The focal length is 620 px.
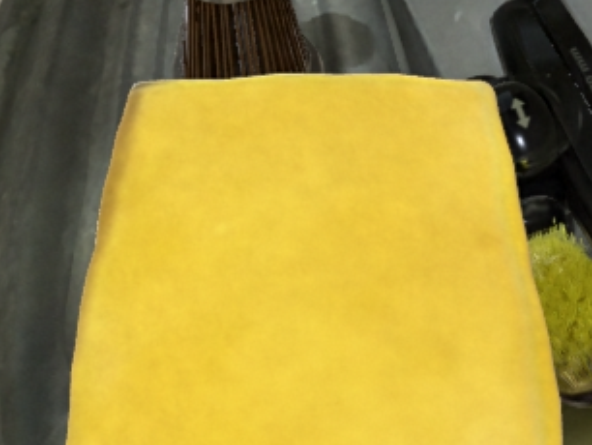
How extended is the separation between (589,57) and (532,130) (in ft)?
0.24

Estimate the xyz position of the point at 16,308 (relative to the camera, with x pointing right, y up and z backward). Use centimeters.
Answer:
(-12.6, -3.7, -25.9)

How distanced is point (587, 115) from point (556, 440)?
33.2 centimetres

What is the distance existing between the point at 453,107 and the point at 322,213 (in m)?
0.03

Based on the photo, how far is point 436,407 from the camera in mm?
79

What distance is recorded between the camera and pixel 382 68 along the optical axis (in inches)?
14.06

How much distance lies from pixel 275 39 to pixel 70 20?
0.16m

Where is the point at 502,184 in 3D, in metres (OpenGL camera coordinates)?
(0.033, 0.006, -0.096)

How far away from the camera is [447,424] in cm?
7.8

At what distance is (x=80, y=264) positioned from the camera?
0.29m

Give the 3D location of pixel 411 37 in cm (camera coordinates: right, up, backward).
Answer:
(9.2, 15.2, -48.8)

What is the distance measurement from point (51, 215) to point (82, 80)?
0.10 metres

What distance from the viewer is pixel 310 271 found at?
0.300ft

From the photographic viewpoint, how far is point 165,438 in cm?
8.1

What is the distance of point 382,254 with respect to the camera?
0.299 feet

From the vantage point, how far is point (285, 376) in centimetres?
8.4

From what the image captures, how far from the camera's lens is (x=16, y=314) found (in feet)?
0.84

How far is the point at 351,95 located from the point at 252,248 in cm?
3.3

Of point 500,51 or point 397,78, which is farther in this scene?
point 500,51
